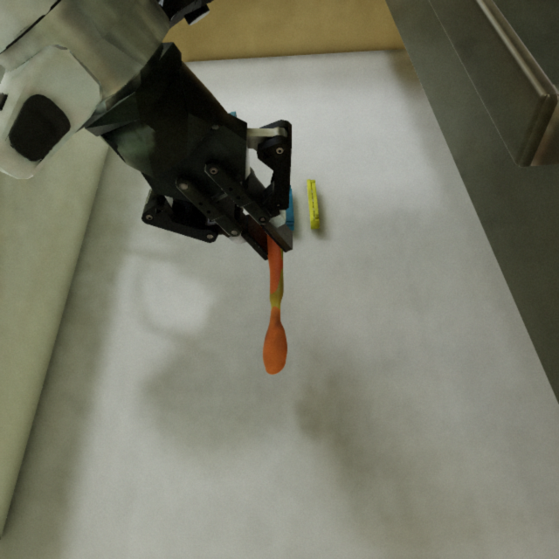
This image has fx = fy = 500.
Along the camera's optical axis, how much farther is the point at (301, 276) than the point at (18, 323)?
Answer:
The extra depth of the point at (301, 276) over the point at (18, 323) is 9.4 centimeters.
how about the yellow clip at (316, 221), is it farther than 110 centimeters from the camera
Answer:
nope
What's the as-the-crow-flies distance from the yellow clip at (316, 221) to the point at (334, 27)?
Answer:
The distance from the yellow clip at (316, 221) to the point at (334, 27) is 36.7 centimeters.
Is the point at (133, 487) more than 20 centimeters from where the picture was taken?
Answer:
yep
Give the 3D distance separating the point at (301, 276) and the point at (396, 442).
Answer:
The Euclidean distance from the point at (301, 276) to the point at (396, 442) measures 17.4 centimeters.
